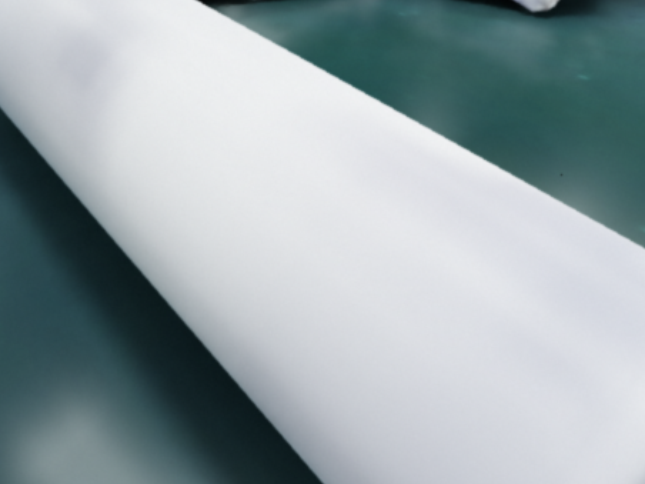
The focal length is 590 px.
Let me know the depth of pixel (200,80).
7.5 centimetres

Let me know the depth of pixel (213,122).
7.0 centimetres

Let me know the depth of pixel (475,6).
22.6 centimetres

